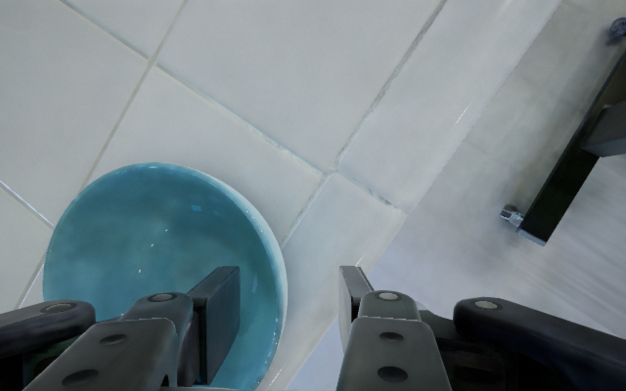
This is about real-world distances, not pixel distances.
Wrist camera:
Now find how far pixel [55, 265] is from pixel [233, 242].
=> 7.2 cm.
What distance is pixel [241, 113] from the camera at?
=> 17.2 cm.
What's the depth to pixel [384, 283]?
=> 105.8 cm.
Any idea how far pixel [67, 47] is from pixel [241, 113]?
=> 11.1 cm.
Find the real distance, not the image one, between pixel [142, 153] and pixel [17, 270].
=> 10.8 cm.
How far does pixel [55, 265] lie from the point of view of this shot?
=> 13.9 cm.
